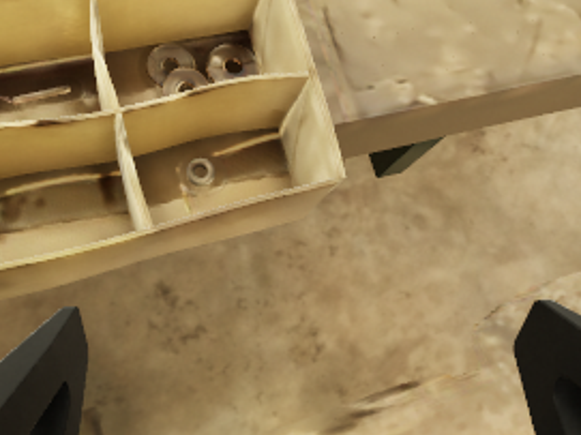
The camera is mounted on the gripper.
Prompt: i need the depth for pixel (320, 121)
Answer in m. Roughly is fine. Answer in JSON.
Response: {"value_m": 0.19}

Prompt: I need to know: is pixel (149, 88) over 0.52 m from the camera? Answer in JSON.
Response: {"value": false}

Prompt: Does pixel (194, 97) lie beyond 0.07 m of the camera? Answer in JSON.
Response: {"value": true}

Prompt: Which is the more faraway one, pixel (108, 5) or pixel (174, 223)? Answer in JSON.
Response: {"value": "pixel (108, 5)"}

